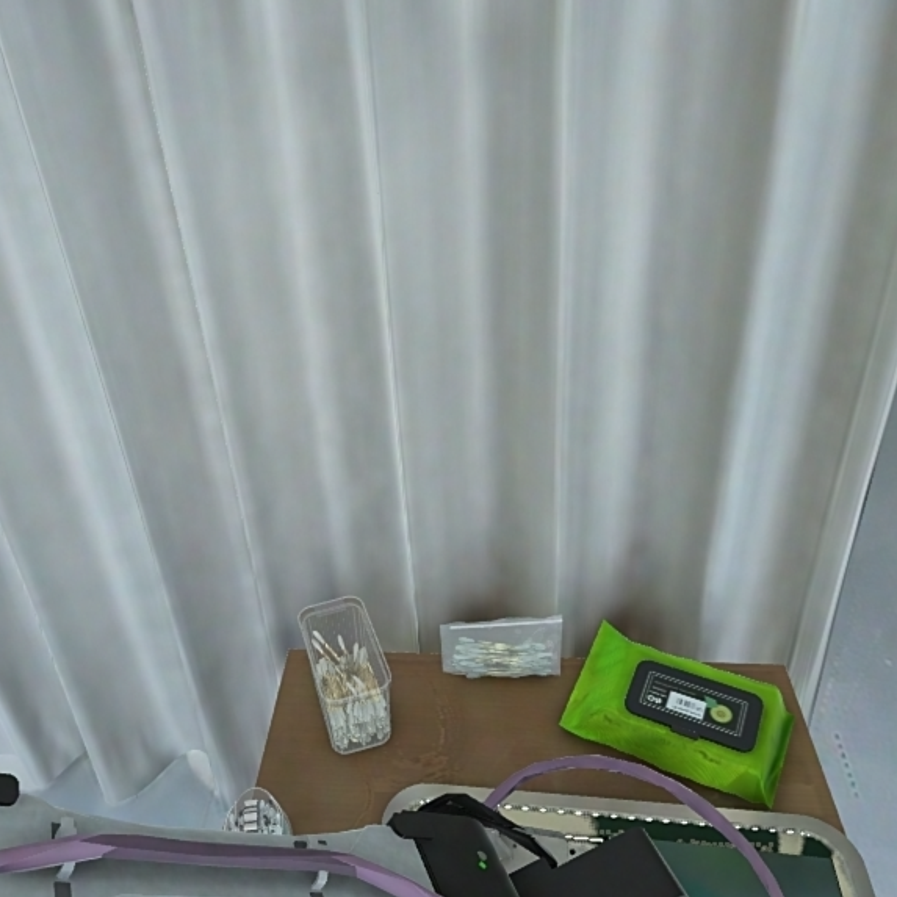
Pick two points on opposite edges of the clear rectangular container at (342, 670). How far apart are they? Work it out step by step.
Real size ≈ 6.3 cm
Edges: (309, 660), (378, 640)
Apparent size = sqrt((378 - 309)^2 + (660 - 640)^2) = 72 px
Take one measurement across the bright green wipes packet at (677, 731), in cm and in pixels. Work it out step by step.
Real size ≈ 10.1 cm
Edges: (663, 770), (704, 664)
Apparent size = sqrt((704 - 663)^2 + (770 - 664)^2) = 114 px
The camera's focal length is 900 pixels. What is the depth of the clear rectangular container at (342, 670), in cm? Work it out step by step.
Depth = focal length * real size / apparent size = 900 * 6.3 / 72 = 78.8 cm
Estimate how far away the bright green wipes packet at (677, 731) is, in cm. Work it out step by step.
Depth = focal length * real size / apparent size = 900 * 10.1 / 114 = 79.7 cm
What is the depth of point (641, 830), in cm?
42.7
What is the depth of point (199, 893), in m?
0.30
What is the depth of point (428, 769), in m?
0.78
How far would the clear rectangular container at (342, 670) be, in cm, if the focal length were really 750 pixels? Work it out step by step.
Depth = focal length * real size / apparent size = 750 * 6.3 / 72 = 65.6 cm
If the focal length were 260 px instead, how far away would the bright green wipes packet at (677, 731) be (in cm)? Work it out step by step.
Depth = focal length * real size / apparent size = 260 * 10.1 / 114 = 23.0 cm
